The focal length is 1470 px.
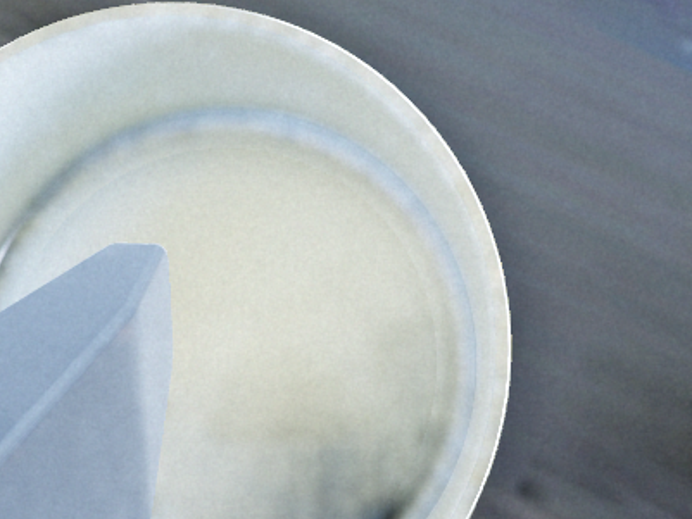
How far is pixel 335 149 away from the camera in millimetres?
187

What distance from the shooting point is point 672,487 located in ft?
0.588

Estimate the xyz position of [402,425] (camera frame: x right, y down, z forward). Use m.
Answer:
(0.007, 0.020, 0.182)

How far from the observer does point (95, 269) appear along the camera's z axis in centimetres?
10.0

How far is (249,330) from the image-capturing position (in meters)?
0.185

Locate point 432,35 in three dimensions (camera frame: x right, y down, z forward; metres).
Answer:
(0.011, -0.029, 0.189)

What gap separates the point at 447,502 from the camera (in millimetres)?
162

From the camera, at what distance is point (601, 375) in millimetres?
182

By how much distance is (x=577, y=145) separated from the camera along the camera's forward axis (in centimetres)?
18.5

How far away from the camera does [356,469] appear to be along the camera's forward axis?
18.1 centimetres

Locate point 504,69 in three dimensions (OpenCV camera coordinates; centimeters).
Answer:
(2.0, -2.4, 18.7)

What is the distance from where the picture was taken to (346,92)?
0.163 m
